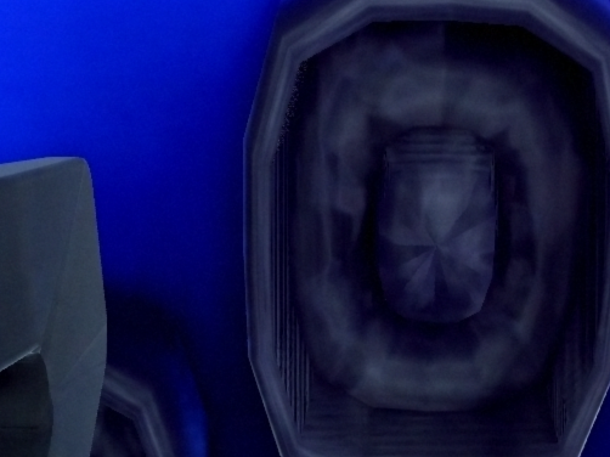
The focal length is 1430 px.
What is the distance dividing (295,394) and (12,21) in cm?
4.0

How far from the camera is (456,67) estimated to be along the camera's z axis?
117 mm

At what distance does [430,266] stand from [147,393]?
2.7cm

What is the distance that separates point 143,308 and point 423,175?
0.031m

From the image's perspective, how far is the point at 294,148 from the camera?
0.122 meters

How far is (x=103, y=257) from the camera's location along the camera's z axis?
132 mm

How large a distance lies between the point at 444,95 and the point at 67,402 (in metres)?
0.047

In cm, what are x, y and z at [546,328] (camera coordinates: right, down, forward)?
(2.2, 0.9, 12.8)

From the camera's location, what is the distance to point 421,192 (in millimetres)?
117

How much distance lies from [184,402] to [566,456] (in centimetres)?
3.5

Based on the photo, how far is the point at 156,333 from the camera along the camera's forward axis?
0.426 feet

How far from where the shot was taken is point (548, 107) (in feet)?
0.387

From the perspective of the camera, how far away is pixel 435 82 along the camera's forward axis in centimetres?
11.8

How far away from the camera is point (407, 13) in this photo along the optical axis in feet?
0.347

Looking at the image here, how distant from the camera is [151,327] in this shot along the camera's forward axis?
0.130 m

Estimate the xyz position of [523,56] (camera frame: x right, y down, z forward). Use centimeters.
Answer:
(1.8, -1.4, 11.6)

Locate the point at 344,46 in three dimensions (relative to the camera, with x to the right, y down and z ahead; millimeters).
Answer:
(3, -15, 117)
